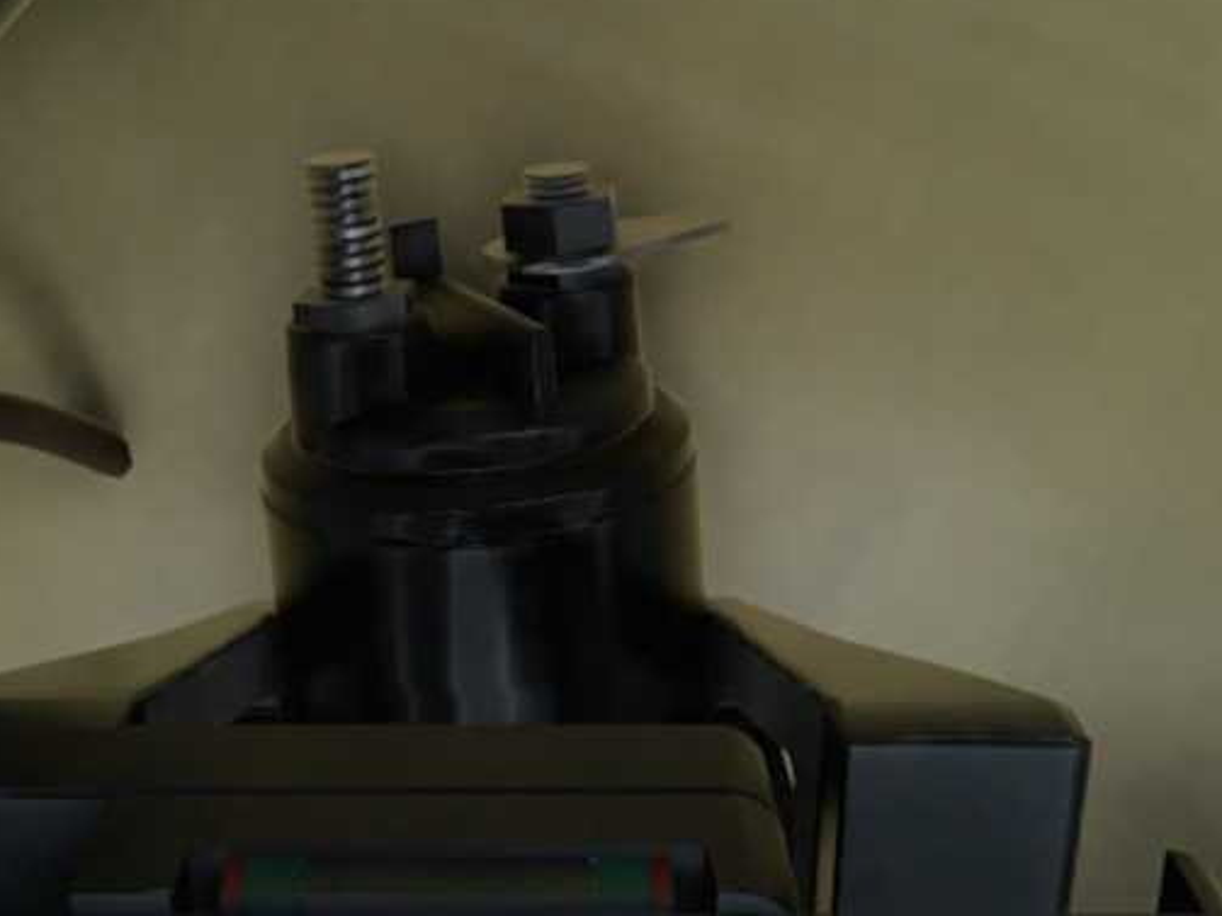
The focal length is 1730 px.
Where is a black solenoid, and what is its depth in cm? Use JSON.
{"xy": [523, 479], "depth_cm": 17.5}
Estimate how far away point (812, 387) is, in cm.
22.0
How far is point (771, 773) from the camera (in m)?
0.192
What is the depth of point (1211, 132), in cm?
20.8
